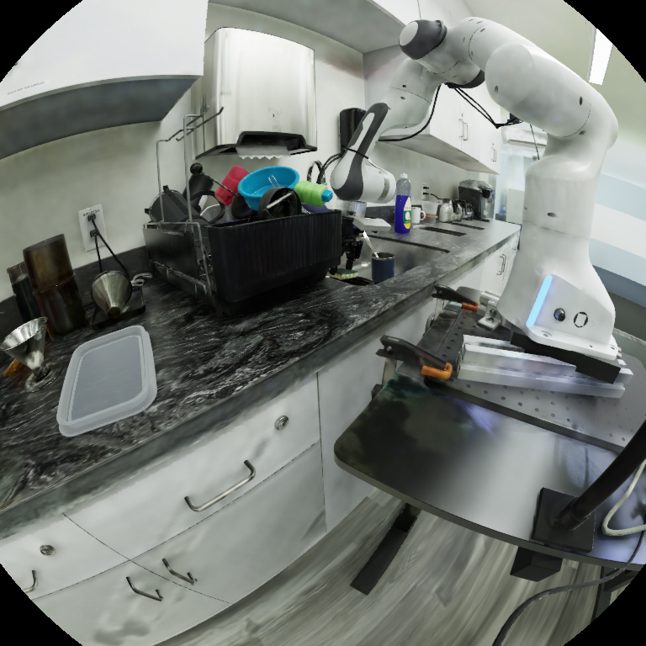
Tell which is farther away: the cabinet door seen at (226, 562) or the clear plastic container lid seen at (122, 360).
Of the cabinet door seen at (226, 562) and the clear plastic container lid seen at (122, 360), the one sitting further away is the cabinet door.
Tell which is farther away: the brown container seen at (50, 258) or the silver conical vessel seen at (24, 345).
Of the brown container seen at (50, 258) and the silver conical vessel seen at (24, 345), the one sitting further away is the brown container.
Tell which is farther away: the spot at (563, 224) or the spot at (93, 336).
Of the spot at (563, 224) and the spot at (93, 336), the one sitting further away is the spot at (93, 336).
Tell which is farther away: the spot at (116, 197) or the black dish rack seen at (298, 262).
Of the spot at (116, 197) and the black dish rack seen at (298, 262), the one sitting further away is the spot at (116, 197).
is the spot at (307, 232) behind the spot at (400, 315) depth-wise
(Y/N)
N.
Estimate the distance between the camera and the spot at (192, 67). Measure in centimetres.
The distance between the lens and the spot at (192, 67) is 31.2 cm.
Distance of the black dish rack seen at (298, 262) relative to the cabinet door seen at (226, 562)? Measure in centimetres.
The straight-line distance between the cabinet door seen at (226, 562) and the black dish rack seen at (298, 262) is 62.0 cm.
Please report the distance between the lens and the spot at (69, 246). Measure in centimetres.
In camera coordinates, the spot at (69, 246) has a depth of 48.8 cm.
